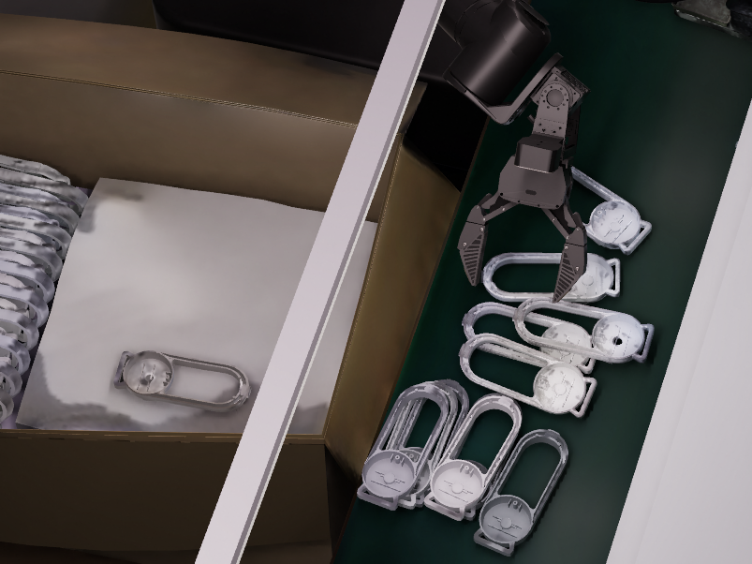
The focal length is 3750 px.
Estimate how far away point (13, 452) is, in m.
4.504
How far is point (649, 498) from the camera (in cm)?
387.9
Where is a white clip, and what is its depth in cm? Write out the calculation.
Pixel: (513, 515)
Edge pixels: (498, 478), (545, 503)
Size in the image = sqrt((545 - 498)**2 + (503 - 478)**2) = 53 px
True size ~ 6.5 cm
Distance = focal length * true size / size in the image = 3750 * 6.5 / 53 = 459.9 cm
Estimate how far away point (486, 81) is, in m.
4.435
